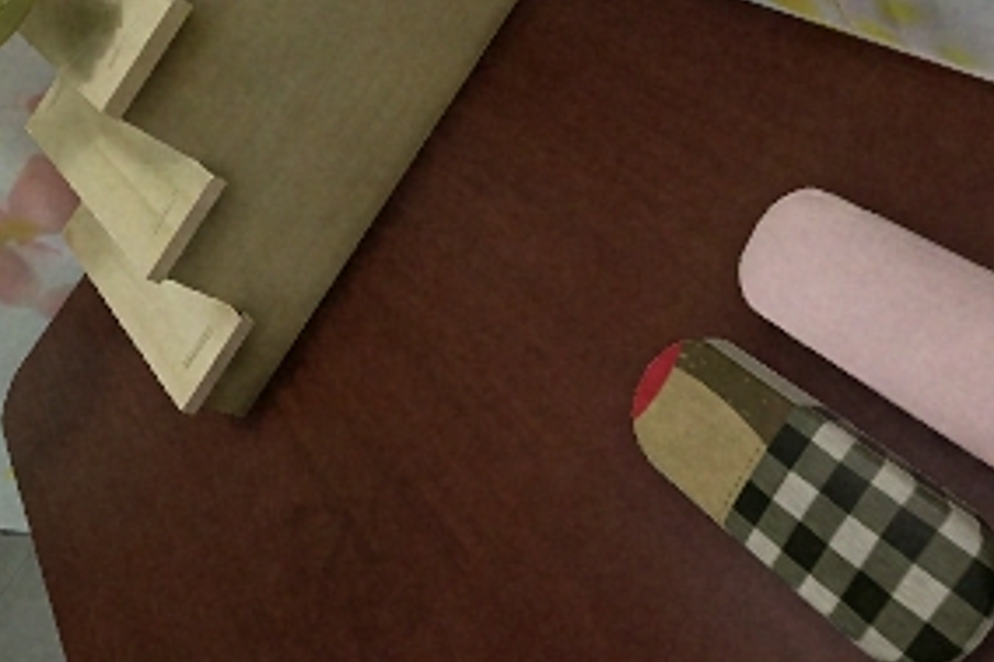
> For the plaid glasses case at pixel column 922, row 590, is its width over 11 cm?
No.
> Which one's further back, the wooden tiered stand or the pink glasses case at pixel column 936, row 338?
The wooden tiered stand.
